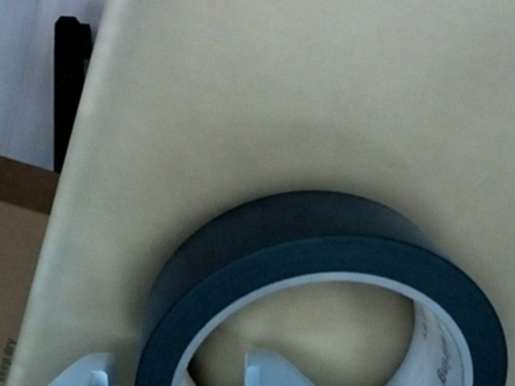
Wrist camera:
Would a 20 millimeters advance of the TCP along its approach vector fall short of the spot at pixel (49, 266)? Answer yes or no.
no

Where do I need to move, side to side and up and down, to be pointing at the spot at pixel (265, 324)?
right 13 millimeters, up 2 millimeters

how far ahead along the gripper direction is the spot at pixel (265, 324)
about 9 millimeters

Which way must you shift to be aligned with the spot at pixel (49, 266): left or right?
left

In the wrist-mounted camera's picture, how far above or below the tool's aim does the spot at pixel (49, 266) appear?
up 15 millimeters

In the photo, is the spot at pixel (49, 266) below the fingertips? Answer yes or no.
no

